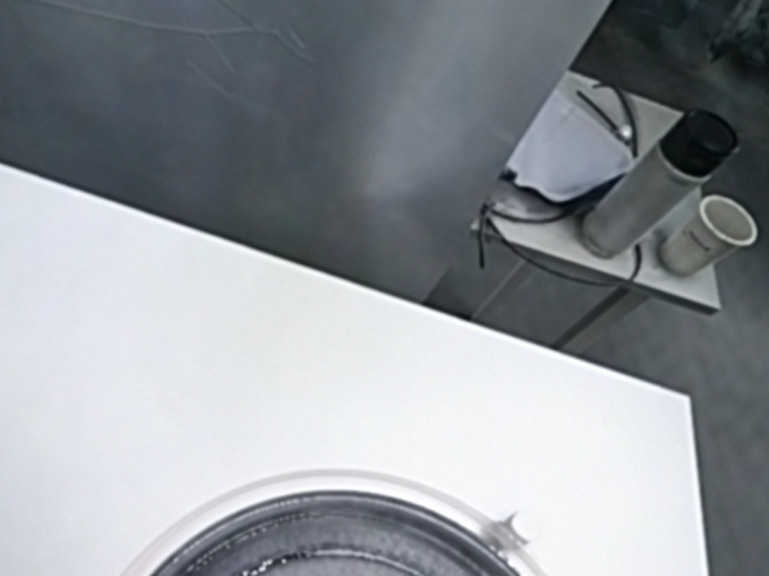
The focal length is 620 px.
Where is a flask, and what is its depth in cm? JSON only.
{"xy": [706, 143], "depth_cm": 64.6}
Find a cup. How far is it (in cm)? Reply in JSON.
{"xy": [719, 230], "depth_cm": 79.4}
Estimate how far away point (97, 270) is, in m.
0.457
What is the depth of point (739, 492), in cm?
142.3
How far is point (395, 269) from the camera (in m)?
0.813
